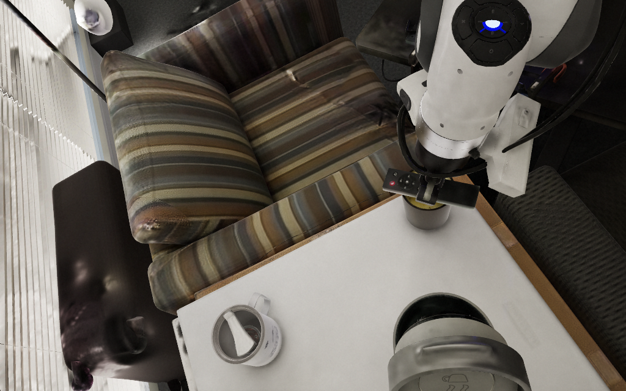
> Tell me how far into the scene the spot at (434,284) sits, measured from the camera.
74.2 cm
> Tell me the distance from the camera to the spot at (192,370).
77.6 cm
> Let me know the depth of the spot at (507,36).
36.6 cm
